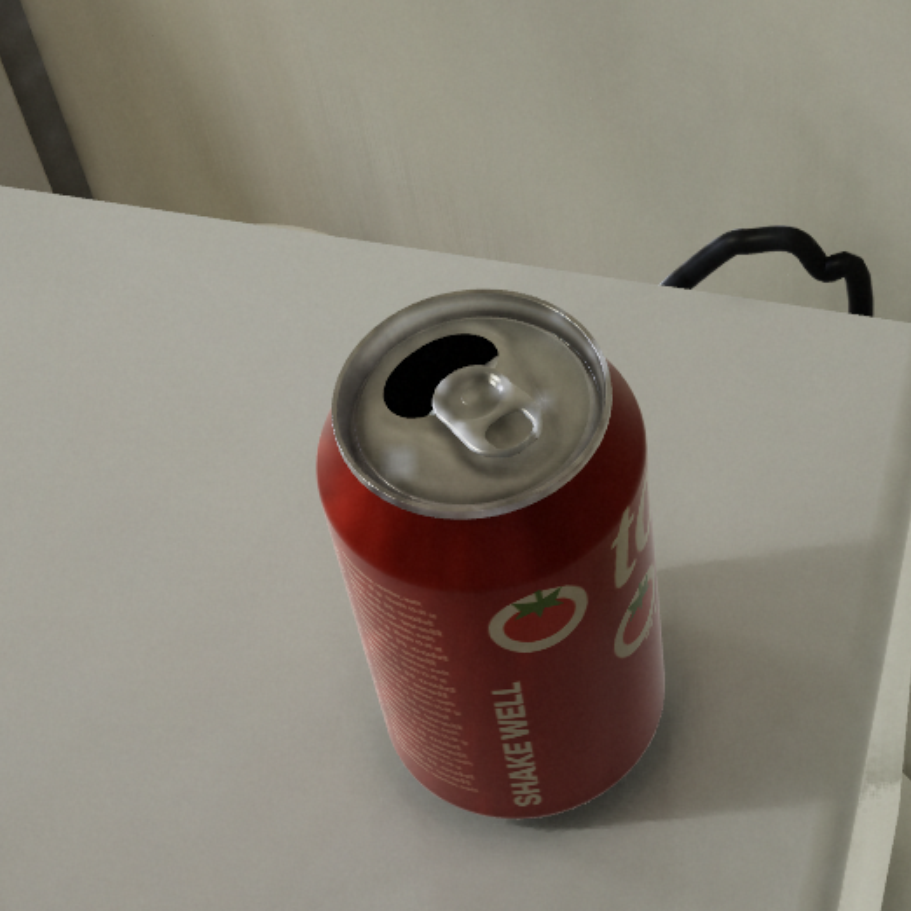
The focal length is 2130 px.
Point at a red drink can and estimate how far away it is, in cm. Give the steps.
Location: (486, 461)
Edge pixels: (340, 566), (654, 542)
Size in the image = sqrt((654 - 340)**2 + (566 - 542)**2) = 315 px
True size ~ 6.3 cm
Depth = focal length * true size / size in the image = 2130 * 6.3 / 315 = 42.6 cm
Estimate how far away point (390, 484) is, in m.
0.401
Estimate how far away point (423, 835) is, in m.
0.486
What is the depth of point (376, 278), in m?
0.587
